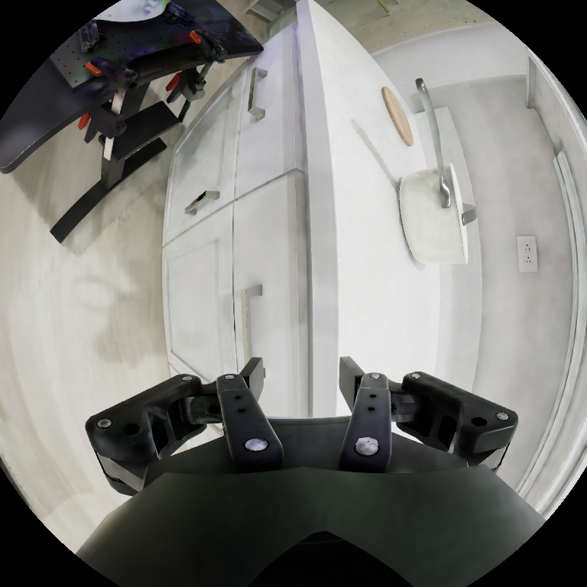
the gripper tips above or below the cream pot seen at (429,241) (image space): below
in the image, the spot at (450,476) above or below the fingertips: below
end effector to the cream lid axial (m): 0.17
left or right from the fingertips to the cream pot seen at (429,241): right
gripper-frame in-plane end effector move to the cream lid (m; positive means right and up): [+0.29, +0.18]
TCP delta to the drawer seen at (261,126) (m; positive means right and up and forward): [-0.06, +0.35, +0.22]
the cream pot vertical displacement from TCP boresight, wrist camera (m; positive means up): +0.13
